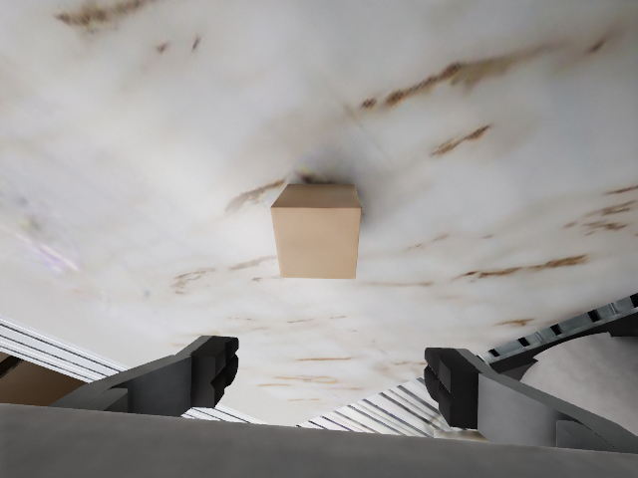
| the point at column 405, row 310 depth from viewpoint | 253 millimeters |
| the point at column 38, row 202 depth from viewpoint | 201 millimeters |
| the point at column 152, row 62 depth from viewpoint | 141 millimeters |
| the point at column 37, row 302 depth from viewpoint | 280 millimeters |
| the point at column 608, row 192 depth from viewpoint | 170 millimeters |
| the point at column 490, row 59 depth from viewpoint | 131 millimeters |
